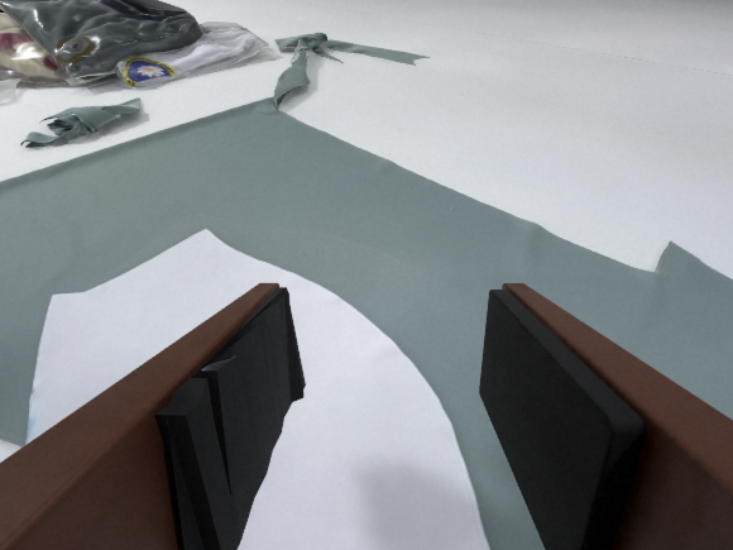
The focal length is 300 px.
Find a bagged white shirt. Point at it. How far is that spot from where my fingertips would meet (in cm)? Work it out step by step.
Where the fingertips would meet: at (388, 343), depth ≈ 6.6 cm
Bagged white shirt: at (197, 56), depth ≈ 51.4 cm
Ahead = object depth − fingertip depth = 51.4 − 6.6 = 44.8 cm
Right of the fingertips ≈ -29.6 cm
Down from the fingertips ≈ -37.7 cm
Total distance = √(ahead² + right² + down²) = √(44.8² + (-29.6)² + (-37.7)²) = 65.6 cm
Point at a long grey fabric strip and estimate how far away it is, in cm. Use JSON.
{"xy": [291, 80], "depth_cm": 45.9}
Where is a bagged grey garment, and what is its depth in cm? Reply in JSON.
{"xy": [137, 24], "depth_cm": 48.6}
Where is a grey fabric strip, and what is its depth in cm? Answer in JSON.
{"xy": [94, 116], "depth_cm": 36.4}
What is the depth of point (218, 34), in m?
0.559
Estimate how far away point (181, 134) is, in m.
0.367
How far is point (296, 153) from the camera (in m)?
0.340
